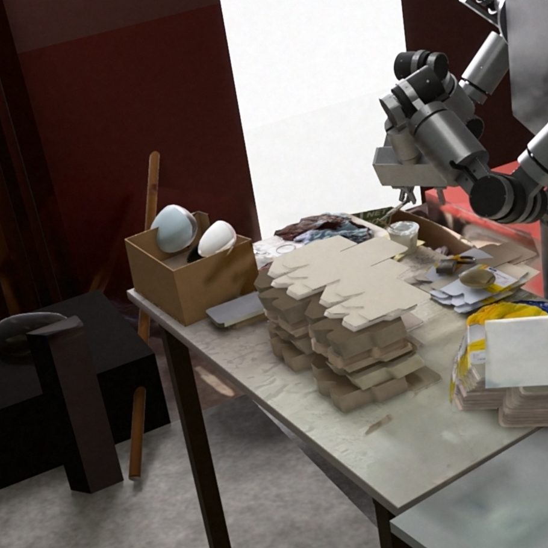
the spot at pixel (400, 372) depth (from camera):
6 ft
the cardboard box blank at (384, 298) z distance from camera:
6 ft
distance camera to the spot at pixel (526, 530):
5 ft
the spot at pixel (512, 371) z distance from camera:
6 ft
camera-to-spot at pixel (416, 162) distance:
7 ft
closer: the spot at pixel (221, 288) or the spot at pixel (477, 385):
the spot at pixel (477, 385)
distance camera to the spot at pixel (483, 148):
6 ft
